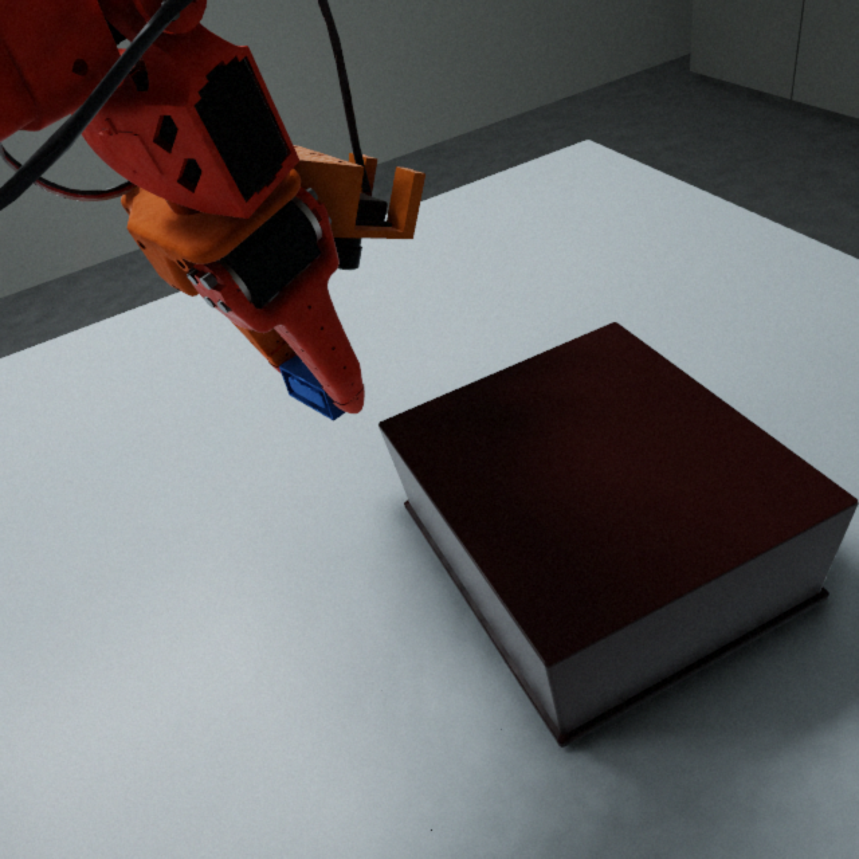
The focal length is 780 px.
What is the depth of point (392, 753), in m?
0.27
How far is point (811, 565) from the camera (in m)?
0.26
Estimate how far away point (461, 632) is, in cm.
30.0
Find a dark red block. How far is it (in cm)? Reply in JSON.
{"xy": [605, 466], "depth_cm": 28.1}
